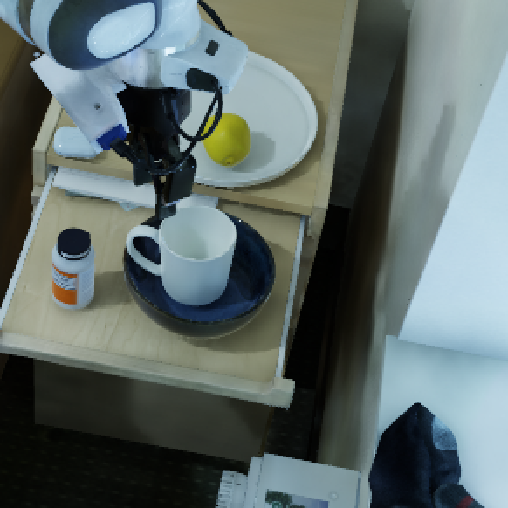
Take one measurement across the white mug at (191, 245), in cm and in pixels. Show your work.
Real size ≈ 11.0 cm
Edges: (160, 277), (225, 213)
Size in pixels = √((225 − 160)² + (277 − 213)²) = 91 px
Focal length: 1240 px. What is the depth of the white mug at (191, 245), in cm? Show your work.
Distance from the camera = focal length × real size ÷ size in pixels = 1240 × 11.0 ÷ 91 = 149.9 cm
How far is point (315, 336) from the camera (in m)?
2.427
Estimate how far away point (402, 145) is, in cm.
182.3
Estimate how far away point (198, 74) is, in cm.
114.5
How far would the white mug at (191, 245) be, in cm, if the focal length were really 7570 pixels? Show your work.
Distance from the camera = focal length × real size ÷ size in pixels = 7570 × 11.0 ÷ 91 = 915.1 cm
